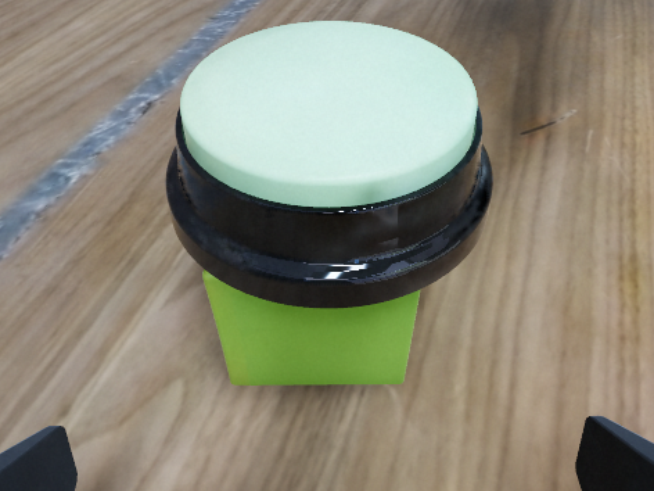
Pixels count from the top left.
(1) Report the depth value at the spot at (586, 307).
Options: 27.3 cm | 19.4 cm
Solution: 19.4 cm
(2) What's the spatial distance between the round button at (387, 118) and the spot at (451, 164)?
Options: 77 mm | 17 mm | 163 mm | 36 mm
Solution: 17 mm
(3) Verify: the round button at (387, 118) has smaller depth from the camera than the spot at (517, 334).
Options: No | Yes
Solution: Yes
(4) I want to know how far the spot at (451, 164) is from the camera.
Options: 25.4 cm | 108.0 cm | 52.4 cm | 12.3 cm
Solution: 12.3 cm
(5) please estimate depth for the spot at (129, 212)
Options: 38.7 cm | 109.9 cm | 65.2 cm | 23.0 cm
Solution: 23.0 cm
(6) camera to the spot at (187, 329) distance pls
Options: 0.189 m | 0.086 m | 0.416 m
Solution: 0.189 m
